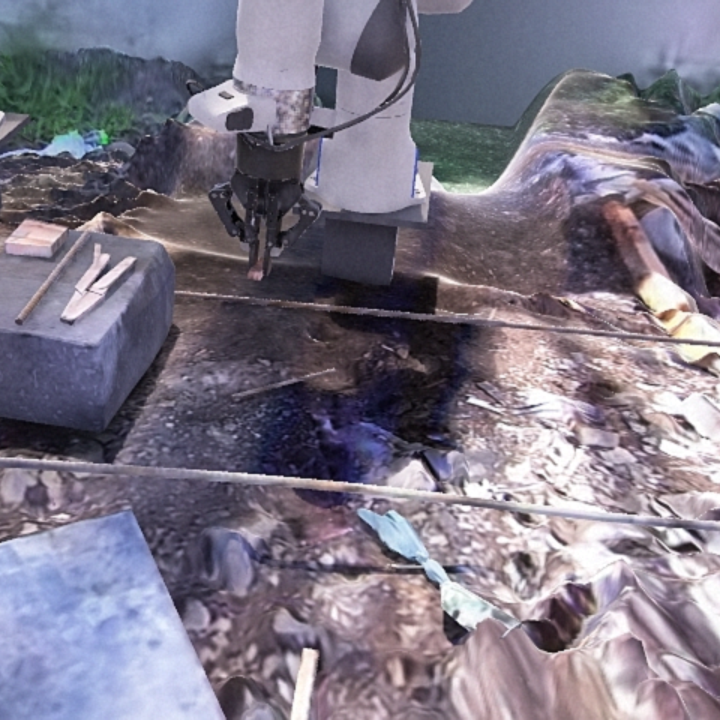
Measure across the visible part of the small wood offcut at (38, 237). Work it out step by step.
Real span ≈ 6.5 cm
Edge pixels: (10, 235), (65, 240)
Span in the image = √((65 − 10)² + (240 − 235)²) = 55 px
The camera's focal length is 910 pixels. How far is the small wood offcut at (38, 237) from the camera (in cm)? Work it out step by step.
Distance from the camera = focal length × real span ÷ span in the image = 910 × 6.5 ÷ 55 = 107.5 cm
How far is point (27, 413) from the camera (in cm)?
100.6
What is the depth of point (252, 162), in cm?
99.2
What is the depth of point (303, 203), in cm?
103.7
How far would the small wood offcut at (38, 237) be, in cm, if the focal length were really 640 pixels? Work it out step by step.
Distance from the camera = focal length × real span ÷ span in the image = 640 × 6.5 ÷ 55 = 75.6 cm
